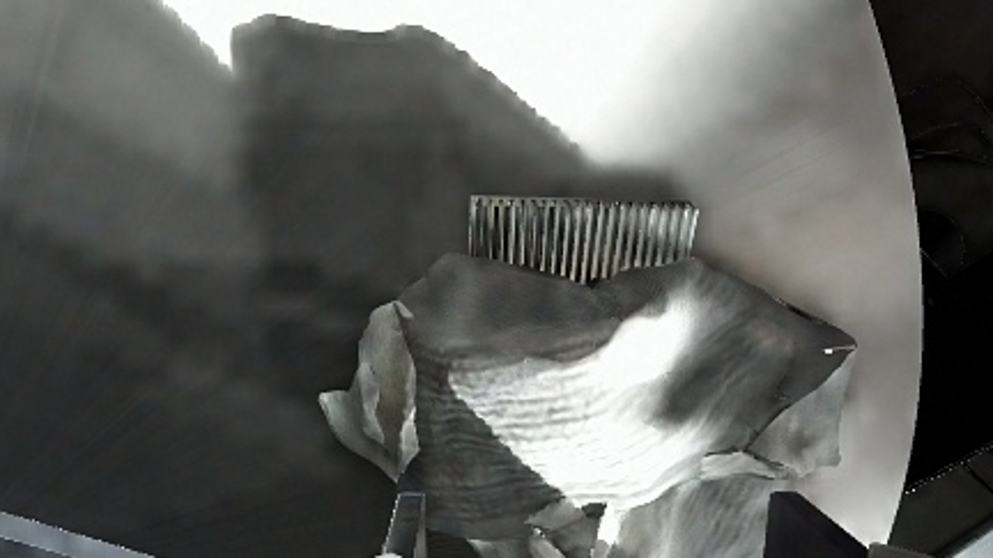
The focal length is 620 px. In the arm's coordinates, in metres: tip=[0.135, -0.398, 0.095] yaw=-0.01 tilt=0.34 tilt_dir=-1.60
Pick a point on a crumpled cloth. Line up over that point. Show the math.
Crumpled cloth: pixel (578, 460)
Going straight down, the gripper lands at: (572, 443)
Offset right in the picture ~ 0.003 m
Offset up in the picture ~ -0.008 m
Picture right, in the arm's axes = (cos(yaw), sin(yaw)) = (cos(-0.01), sin(-0.01)) = (1.000, -0.010)
Picture up, in the arm's axes = (-sin(yaw), cos(yaw)) = (0.010, 1.000)
Move = offset right * picture right + offset up * picture up = 0.003 * (1.000, -0.010) + (-0.008) * (0.010, 1.000) = (0.003, -0.008) m
Target = tip + move = (0.135, -0.398) + (0.003, -0.008) = (0.138, -0.406) m
Distance to move = sqrt(0.003**2 + (-0.008)**2) = 0.009 m
Lined up already (within 0.02 m)? 0.009 < 0.02, so yes
